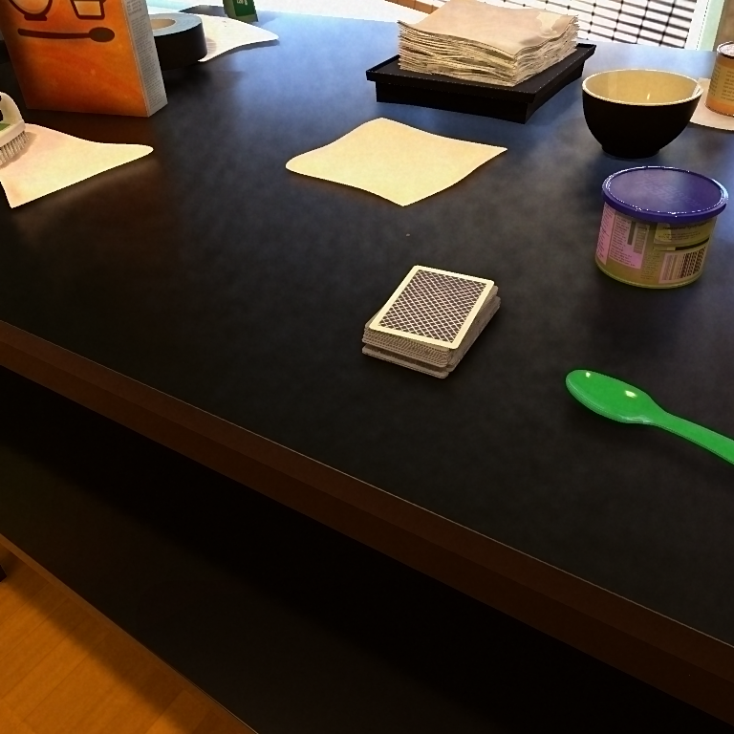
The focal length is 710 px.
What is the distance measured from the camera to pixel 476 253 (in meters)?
0.592

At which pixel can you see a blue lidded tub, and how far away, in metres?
(623,235), 0.525 metres

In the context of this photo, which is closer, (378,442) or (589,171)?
(378,442)

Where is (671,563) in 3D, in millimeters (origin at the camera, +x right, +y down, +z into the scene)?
(147, 95, 344)

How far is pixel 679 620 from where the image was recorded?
12.60 inches

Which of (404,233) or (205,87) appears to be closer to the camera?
(404,233)

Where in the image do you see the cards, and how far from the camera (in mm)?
(413, 309), 499 mm

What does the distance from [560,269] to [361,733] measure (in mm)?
409

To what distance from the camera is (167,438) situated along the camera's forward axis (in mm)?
562

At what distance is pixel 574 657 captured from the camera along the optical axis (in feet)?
2.039

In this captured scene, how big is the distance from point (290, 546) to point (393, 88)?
56.9 cm

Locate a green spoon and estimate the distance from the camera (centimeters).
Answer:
[590,393], 43.9 centimeters

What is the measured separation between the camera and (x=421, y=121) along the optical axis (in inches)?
33.42

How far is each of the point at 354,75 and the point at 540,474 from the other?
2.598 feet

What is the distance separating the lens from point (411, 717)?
1.927ft

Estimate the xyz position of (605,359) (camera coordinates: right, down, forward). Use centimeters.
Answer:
(15.8, -0.5, 47.1)

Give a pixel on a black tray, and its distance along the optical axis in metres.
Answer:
(522, 104), 0.811 metres

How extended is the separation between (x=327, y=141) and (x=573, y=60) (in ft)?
1.121

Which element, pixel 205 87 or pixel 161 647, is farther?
pixel 205 87

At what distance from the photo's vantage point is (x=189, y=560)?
724mm

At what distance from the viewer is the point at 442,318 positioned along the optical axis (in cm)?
48.8

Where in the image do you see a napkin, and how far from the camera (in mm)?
(35,161), 803 mm
